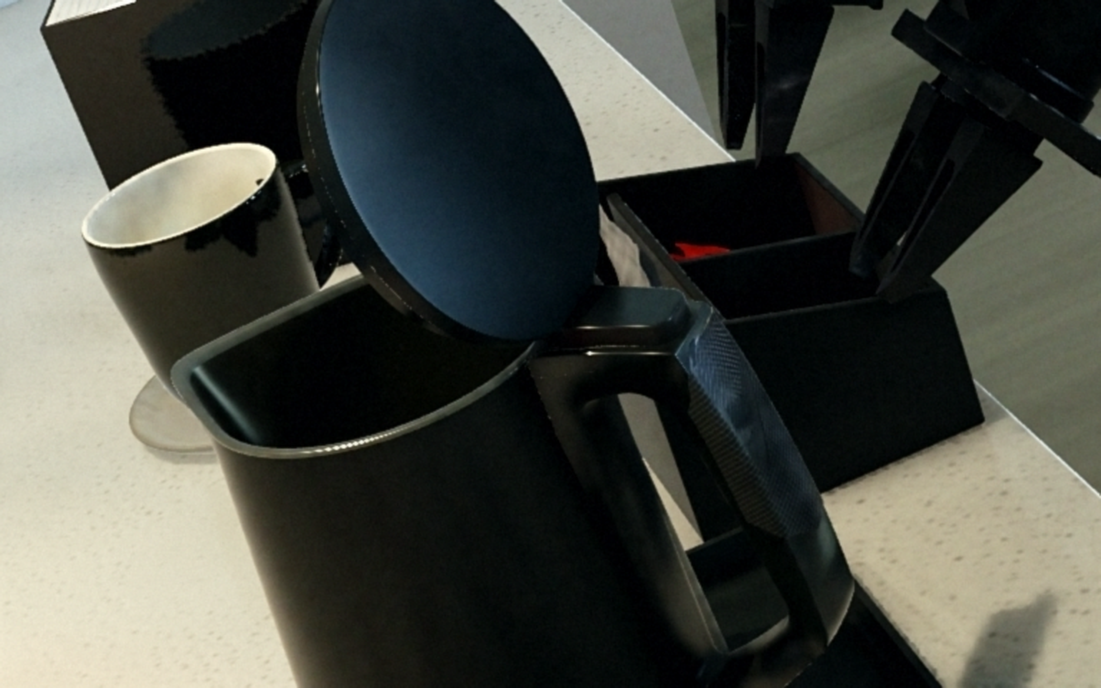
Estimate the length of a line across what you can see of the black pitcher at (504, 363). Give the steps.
Real size ≈ 14.4 cm
Edges: (225, 477), (680, 292)
Size in pixels = sqrt((680 - 225)^2 + (477 - 292)^2) = 491 px
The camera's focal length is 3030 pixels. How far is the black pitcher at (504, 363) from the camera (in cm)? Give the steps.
Depth = focal length * real size / size in pixels = 3030 * 14.4 / 491 = 88.9 cm
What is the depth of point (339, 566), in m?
0.873
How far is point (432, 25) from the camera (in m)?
0.854
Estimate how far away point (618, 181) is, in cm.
120.7
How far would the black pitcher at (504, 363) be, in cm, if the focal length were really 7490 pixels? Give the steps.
Depth = focal length * real size / size in pixels = 7490 * 14.4 / 491 = 219.7 cm
